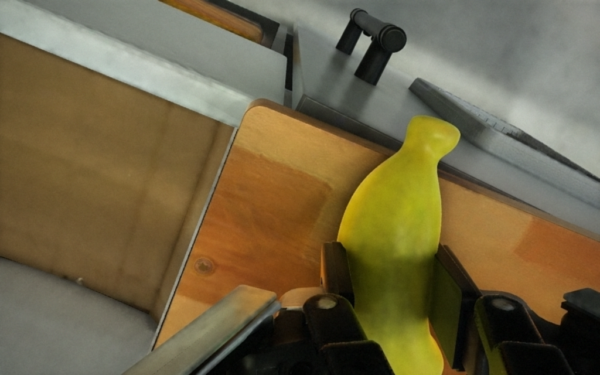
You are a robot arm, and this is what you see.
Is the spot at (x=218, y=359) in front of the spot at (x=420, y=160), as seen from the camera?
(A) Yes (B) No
A
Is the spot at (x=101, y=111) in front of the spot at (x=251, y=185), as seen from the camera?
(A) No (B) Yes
A
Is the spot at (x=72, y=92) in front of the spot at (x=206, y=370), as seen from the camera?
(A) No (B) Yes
A
